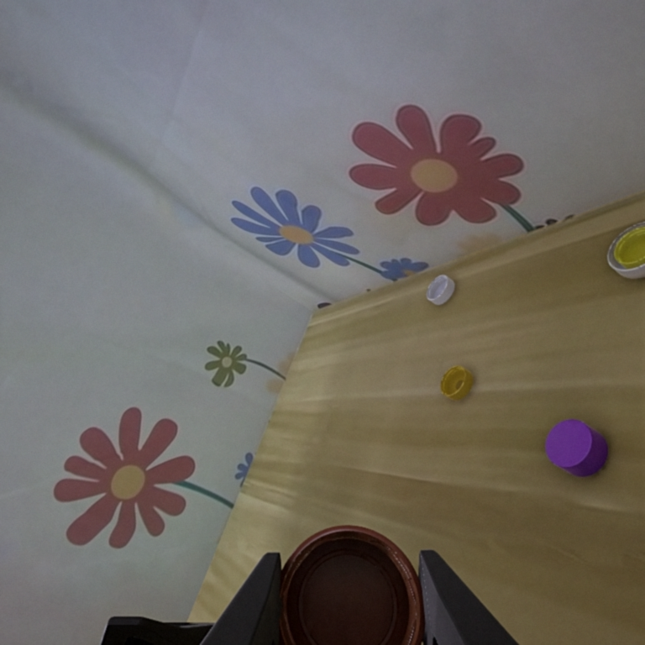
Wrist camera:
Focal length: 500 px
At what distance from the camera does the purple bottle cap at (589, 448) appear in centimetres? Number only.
29.7
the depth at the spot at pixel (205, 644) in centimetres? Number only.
6.9
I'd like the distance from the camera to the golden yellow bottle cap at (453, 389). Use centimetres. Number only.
44.7
